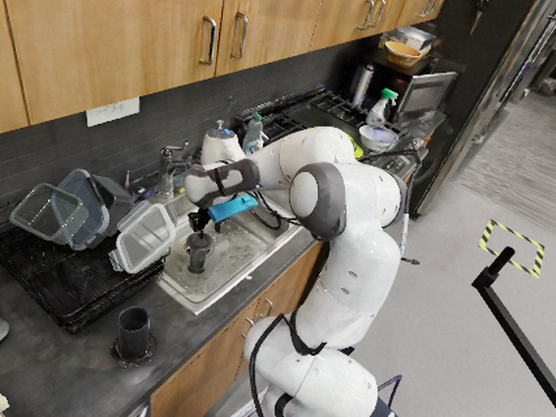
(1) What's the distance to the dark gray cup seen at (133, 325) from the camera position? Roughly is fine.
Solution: From the lens, the dark gray cup seen at (133, 325) is about 0.9 m away.
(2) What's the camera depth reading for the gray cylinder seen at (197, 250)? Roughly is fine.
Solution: Along the camera's viewing axis, the gray cylinder seen at (197, 250) is 1.2 m out.
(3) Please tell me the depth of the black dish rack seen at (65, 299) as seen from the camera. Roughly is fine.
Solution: The camera's distance to the black dish rack seen at (65, 299) comes out to 1.0 m.
